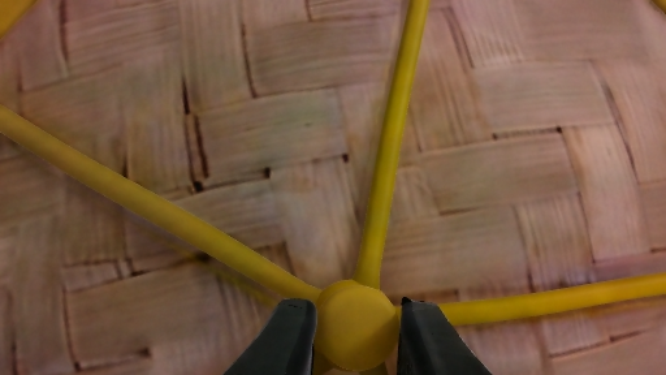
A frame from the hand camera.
The z-distance from the camera to point (161, 224) is 12.8 centimetres.
The z-distance from the camera to point (195, 233) is 12.6 centimetres.
The z-distance from the camera to point (394, 274) is 12.7 centimetres.
The z-distance from the camera to point (173, 370) is 12.6 centimetres.
The z-distance from the camera to point (472, 177) is 13.3 centimetres.
The z-distance from the camera to point (290, 238) is 12.8 centimetres.
Point (549, 83) appears at a camera distance of 14.1 centimetres.
